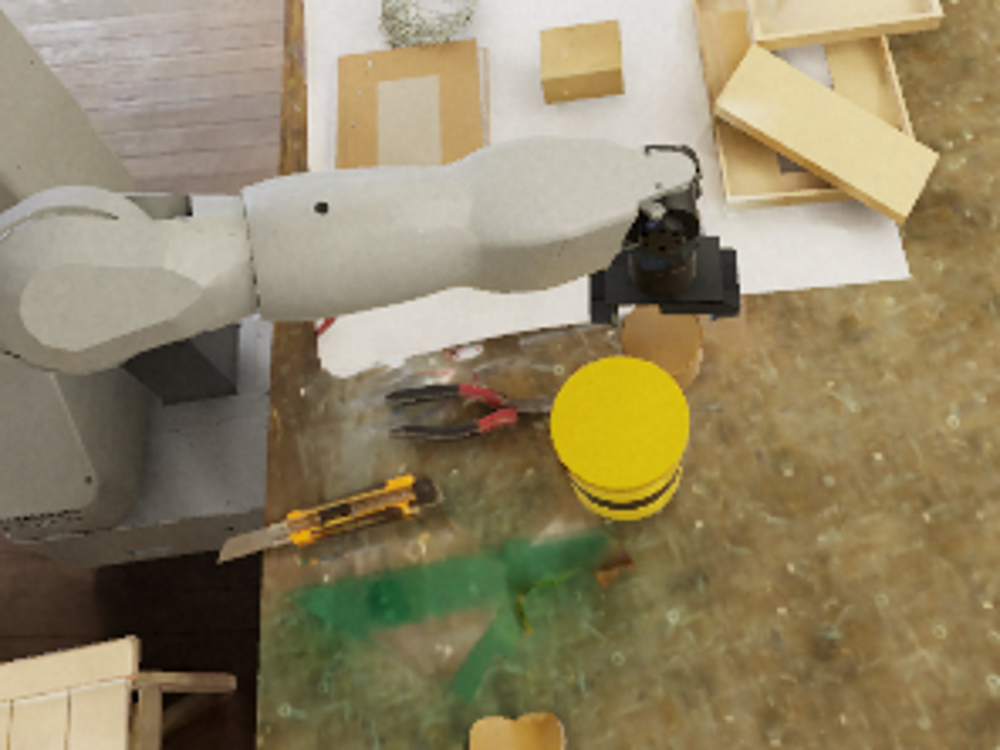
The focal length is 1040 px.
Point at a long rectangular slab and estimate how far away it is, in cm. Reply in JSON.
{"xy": [853, 133], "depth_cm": 107.1}
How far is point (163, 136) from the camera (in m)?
2.222
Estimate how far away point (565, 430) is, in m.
0.871
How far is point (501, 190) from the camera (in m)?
0.745
